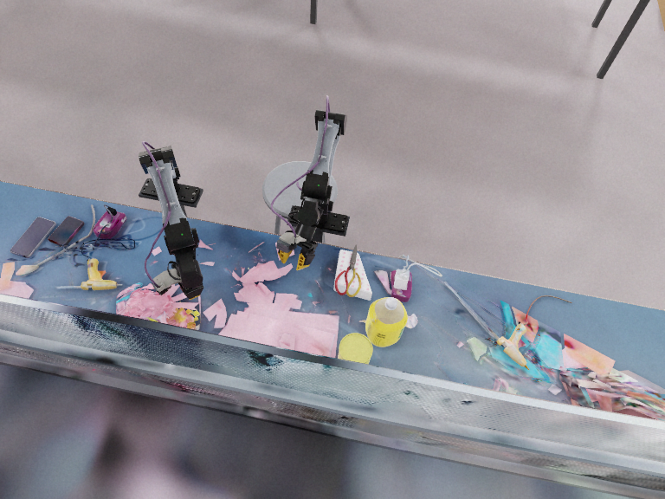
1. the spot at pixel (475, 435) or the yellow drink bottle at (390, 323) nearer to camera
spot at pixel (475, 435)
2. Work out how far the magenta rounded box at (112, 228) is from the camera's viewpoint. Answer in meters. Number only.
1.69
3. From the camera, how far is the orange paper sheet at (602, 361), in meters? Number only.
1.56
